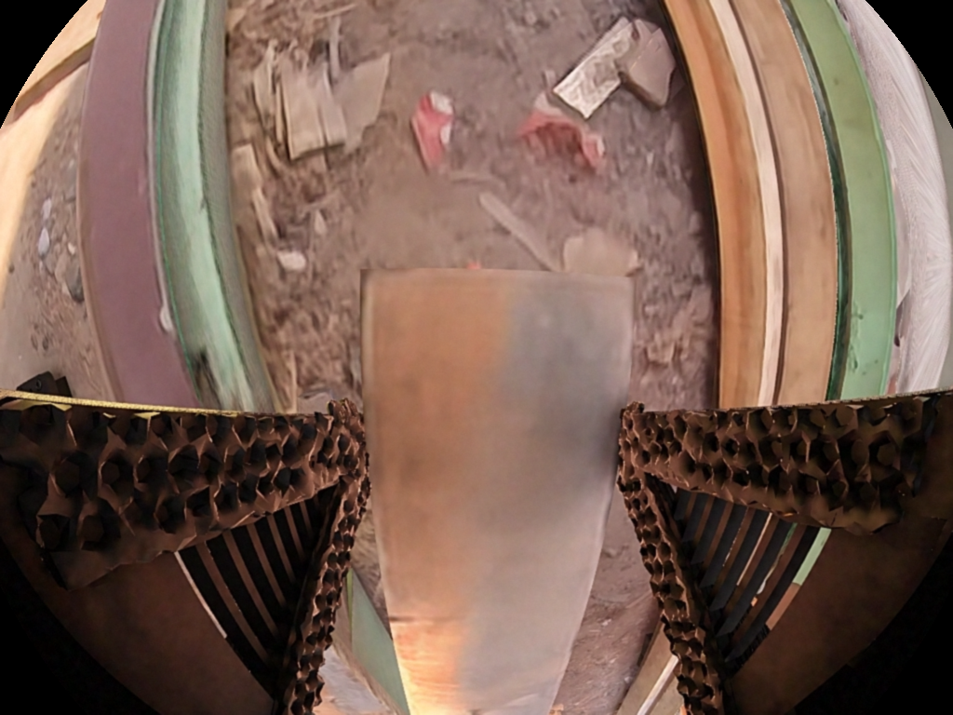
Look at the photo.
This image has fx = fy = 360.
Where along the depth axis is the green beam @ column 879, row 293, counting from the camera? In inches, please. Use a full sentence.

The camera depth at the green beam @ column 879, row 293 is 7.8 inches.

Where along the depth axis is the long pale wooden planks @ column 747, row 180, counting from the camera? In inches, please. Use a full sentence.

The camera depth at the long pale wooden planks @ column 747, row 180 is 6.6 inches.

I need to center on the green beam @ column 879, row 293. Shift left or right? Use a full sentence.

The side of the gripper that the green beam @ column 879, row 293 is on is the right.

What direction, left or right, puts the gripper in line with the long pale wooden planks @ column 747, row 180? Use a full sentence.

Aligning the TCP with the long pale wooden planks @ column 747, row 180 requires a shift to the right.

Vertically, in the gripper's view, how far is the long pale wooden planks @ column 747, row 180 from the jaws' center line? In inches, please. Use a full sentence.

In the gripper's own frame, the long pale wooden planks @ column 747, row 180's up/down displacement from the approach line is 4.3 inches up.

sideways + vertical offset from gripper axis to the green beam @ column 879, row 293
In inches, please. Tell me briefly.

It's 15.6 inches right and 2.2 inches up.

